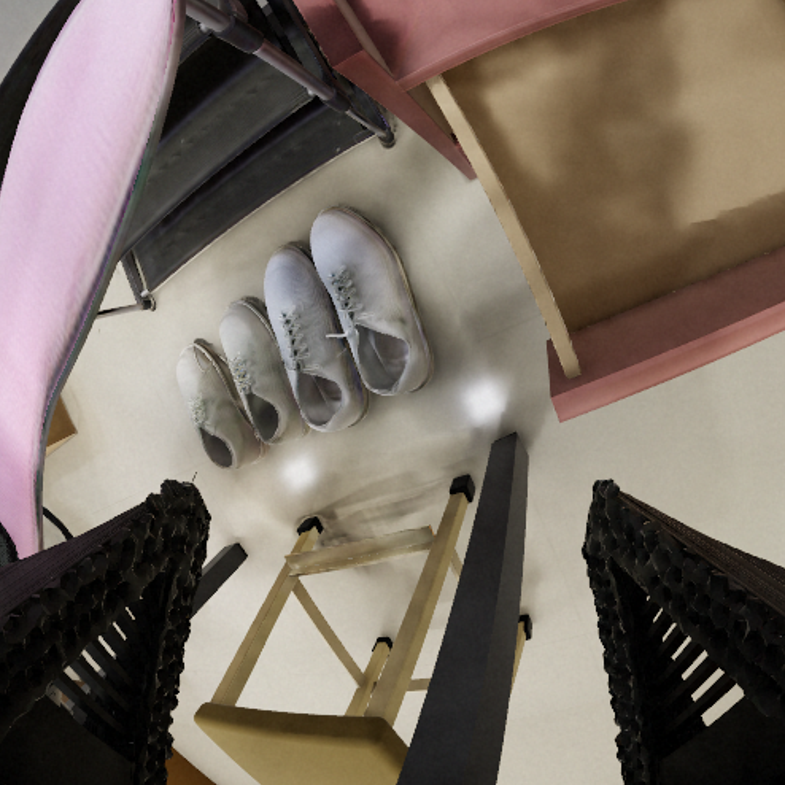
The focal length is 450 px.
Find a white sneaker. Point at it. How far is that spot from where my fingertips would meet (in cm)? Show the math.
Where the fingertips would meet: at (394, 510), depth ≈ 9.8 cm
White sneaker: at (380, 301), depth ≈ 58.2 cm
Ahead = object depth - fingertip depth = 58.2 - 9.8 = 48.4 cm
Right of the fingertips ≈ -2.6 cm
Down from the fingertips ≈ -14.5 cm
Total distance = √(ahead² + right² + down²) = √(48.4² + (-2.6)² + (-14.5)²) = 50.6 cm
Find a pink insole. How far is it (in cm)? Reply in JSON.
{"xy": [85, 113], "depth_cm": 8.2}
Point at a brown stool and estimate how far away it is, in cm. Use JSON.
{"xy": [278, 758], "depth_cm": 36.7}
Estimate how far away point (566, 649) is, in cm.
75.6
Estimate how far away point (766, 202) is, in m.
0.291
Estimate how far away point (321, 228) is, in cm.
59.5
